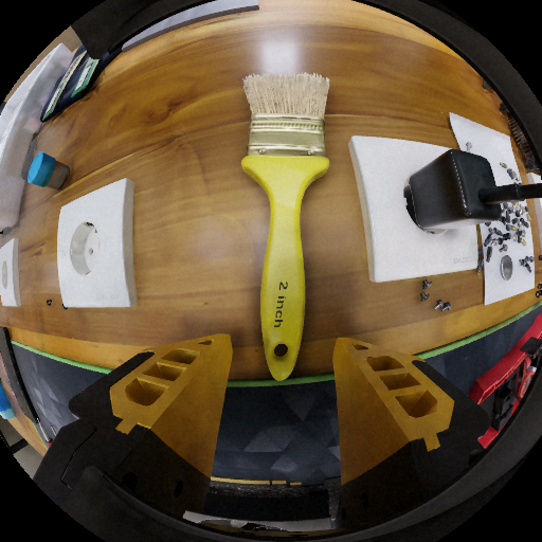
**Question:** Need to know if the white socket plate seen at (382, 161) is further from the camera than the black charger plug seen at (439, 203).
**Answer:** yes

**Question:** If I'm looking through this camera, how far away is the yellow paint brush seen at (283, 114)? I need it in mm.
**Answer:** 103 mm

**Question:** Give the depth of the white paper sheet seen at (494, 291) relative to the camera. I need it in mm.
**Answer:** 103 mm

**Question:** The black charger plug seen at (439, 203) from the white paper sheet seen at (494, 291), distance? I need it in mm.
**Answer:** 110 mm

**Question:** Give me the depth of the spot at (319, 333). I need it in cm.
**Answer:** 11.6 cm

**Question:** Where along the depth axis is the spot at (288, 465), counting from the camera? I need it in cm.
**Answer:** 11.5 cm

